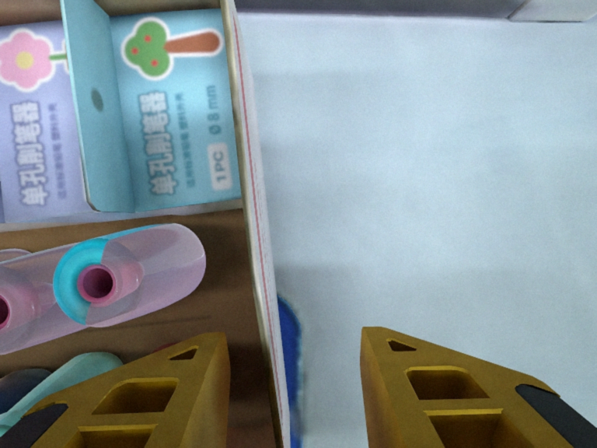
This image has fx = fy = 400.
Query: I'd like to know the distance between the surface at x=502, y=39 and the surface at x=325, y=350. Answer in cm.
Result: Somewhere around 15.8cm.
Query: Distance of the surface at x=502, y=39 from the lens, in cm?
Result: Depth: 17.7cm.
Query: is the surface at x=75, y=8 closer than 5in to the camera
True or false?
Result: True.
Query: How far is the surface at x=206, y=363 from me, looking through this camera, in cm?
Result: Somewhere near 7.3cm.
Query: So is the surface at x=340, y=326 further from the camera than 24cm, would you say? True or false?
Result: False.
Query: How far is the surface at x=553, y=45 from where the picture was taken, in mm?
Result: 178mm from the camera.
